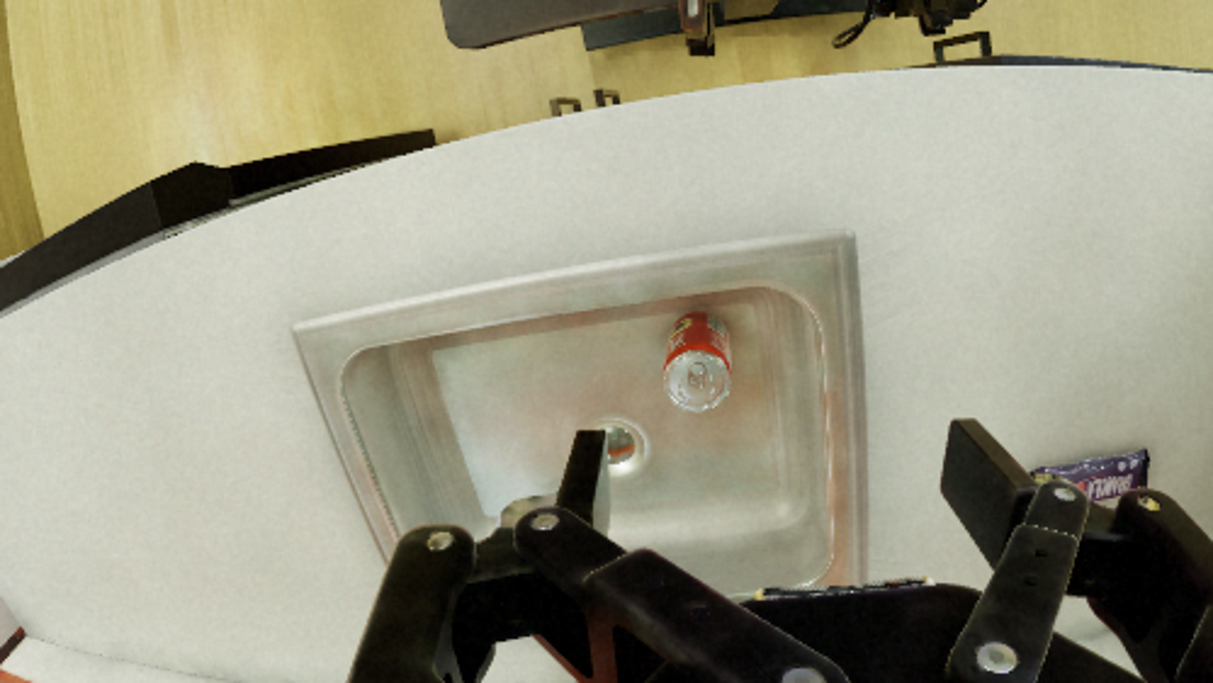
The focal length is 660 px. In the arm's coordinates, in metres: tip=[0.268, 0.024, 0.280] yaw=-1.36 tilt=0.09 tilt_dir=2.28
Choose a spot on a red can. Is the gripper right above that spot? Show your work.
Red can: pixel (703, 336)
Where the gripper would land: (733, 219)
Gap right in the picture: about -0.023 m
Gap up in the picture: about -0.103 m
Picture right, in the arm's axes = (cos(yaw), sin(yaw)) = (cos(-1.36), sin(-1.36)) = (0.209, -0.978)
Picture up, in the arm's axes = (-sin(yaw), cos(yaw)) = (0.978, 0.209)
Move = gap right * picture right + gap up * picture up = -0.023 * (0.209, -0.978) + (-0.103) * (0.978, 0.209) = (-0.106, 0.001) m
Goal = tip + move = (0.268, 0.024) + (-0.106, 0.001) = (0.162, 0.025) m
Length of the move = sqrt((-0.106)^2 + 0.001^2) = 0.106 m
Lined up (within 0.02 m)? 0.106 >= 0.02, so no
